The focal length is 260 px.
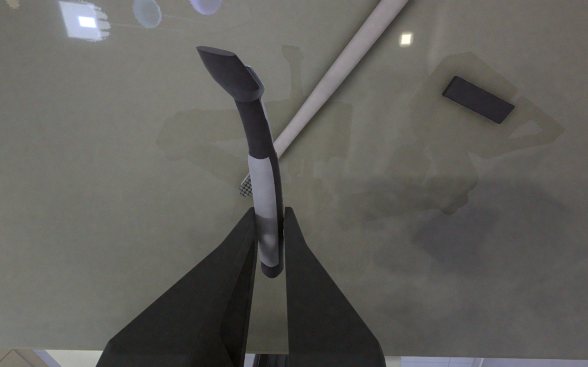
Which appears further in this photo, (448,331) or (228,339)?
(448,331)

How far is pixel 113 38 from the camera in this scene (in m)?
0.151

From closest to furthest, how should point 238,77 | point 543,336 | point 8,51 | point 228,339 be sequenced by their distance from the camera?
point 238,77 → point 228,339 → point 8,51 → point 543,336

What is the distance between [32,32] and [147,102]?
73 millimetres

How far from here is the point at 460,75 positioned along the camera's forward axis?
0.469ft

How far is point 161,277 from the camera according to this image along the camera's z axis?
9.77 inches

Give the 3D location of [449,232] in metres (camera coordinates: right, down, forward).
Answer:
(0.115, 0.036, 0.192)

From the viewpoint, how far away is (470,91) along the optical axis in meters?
0.142

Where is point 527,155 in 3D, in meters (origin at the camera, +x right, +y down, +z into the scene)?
(0.145, -0.017, 0.160)

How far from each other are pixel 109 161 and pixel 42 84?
6.0 cm

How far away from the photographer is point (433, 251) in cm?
20.2

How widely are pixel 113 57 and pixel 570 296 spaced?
1.238 feet

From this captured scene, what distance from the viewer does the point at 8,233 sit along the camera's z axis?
240 millimetres

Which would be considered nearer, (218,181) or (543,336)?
(218,181)

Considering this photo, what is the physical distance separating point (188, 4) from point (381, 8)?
0.332 ft

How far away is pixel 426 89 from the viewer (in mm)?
148

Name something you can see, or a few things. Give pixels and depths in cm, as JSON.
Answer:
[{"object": "blade cartridge", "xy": [494, 105], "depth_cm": 14.4}, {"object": "toothbrush", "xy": [355, 53], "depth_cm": 13.4}, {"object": "razor handle", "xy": [267, 204], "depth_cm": 10.5}]

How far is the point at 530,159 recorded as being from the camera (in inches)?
6.34
